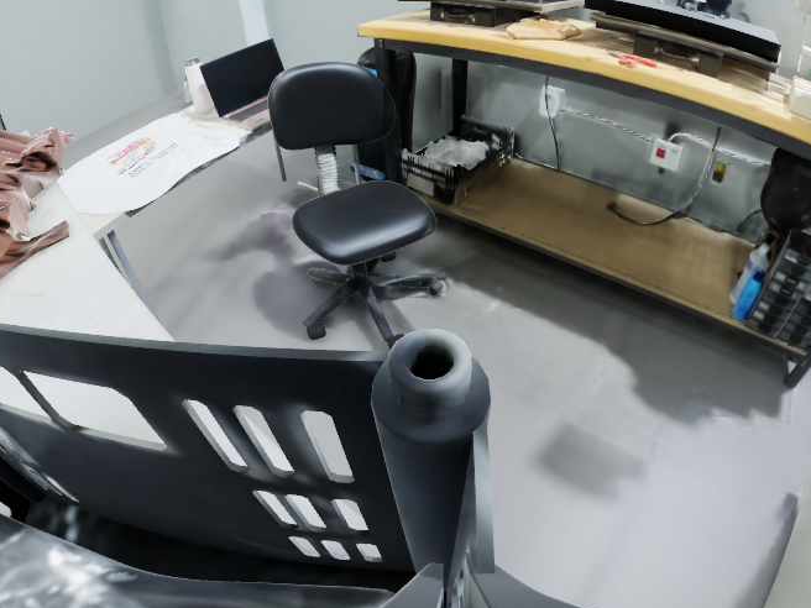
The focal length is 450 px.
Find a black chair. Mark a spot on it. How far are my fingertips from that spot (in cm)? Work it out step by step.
Where the fingertips would meet: at (453, 584), depth ≈ 7.4 cm
Black chair: at (369, 214), depth ≈ 135.8 cm
Forward = object depth - fingertip depth = 135.8 - 7.4 = 128.4 cm
Right of the fingertips ≈ -23.2 cm
Down from the fingertips ≈ -22.2 cm
Distance = √(forward² + right² + down²) = √(128.4² + (-23.2)² + (-22.2)²) = 132.4 cm
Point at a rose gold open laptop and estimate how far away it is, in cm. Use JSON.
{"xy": [242, 89], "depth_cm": 149.4}
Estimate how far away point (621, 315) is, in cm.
154.4
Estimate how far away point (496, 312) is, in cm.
156.8
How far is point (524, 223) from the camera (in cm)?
169.4
